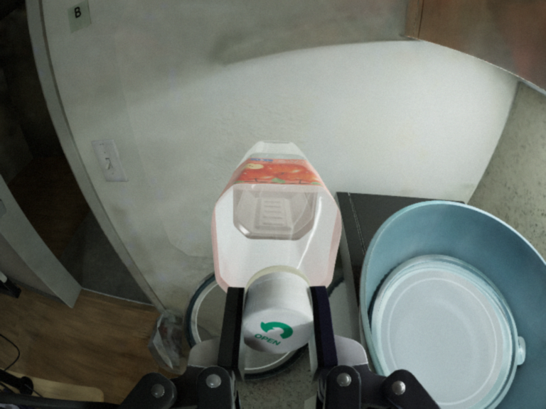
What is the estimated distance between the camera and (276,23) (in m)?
0.316

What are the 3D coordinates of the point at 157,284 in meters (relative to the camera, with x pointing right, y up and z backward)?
(-0.435, -0.301, -0.859)

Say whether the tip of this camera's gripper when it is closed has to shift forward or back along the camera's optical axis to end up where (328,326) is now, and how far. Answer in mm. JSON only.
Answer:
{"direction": "back", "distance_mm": 24}

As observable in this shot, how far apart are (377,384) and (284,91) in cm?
40.9

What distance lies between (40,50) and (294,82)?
0.530m

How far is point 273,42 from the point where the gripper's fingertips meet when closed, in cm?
36.9

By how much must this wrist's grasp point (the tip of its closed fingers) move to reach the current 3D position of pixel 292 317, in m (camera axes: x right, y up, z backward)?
(0.005, 0.001, 0.023)

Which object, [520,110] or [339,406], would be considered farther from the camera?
[520,110]

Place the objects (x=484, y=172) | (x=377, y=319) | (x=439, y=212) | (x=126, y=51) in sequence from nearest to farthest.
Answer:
1. (x=377, y=319)
2. (x=439, y=212)
3. (x=126, y=51)
4. (x=484, y=172)

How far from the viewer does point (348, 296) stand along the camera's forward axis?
33.4 centimetres

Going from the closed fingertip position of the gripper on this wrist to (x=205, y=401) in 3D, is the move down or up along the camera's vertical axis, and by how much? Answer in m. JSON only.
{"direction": "down", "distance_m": 0.019}

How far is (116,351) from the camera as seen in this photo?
114.1 cm

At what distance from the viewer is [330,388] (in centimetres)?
6.5

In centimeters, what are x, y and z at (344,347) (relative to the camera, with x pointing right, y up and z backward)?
(2.7, -5.4, -8.3)

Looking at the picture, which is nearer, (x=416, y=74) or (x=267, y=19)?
(x=267, y=19)

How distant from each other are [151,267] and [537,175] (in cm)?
106.7

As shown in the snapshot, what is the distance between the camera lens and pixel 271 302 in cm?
9.0

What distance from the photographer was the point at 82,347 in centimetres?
110.7

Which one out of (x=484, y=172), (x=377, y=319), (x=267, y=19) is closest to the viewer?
(x=377, y=319)

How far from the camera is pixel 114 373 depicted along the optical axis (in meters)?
1.038

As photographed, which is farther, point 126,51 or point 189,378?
point 126,51

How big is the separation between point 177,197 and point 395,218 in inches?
18.51

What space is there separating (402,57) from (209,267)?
0.725 metres

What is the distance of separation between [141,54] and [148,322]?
4.892 ft

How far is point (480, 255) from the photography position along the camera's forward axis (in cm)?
27.4

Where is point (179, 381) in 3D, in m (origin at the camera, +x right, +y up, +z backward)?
(-0.033, -0.062, -0.070)

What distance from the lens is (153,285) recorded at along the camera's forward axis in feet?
2.842
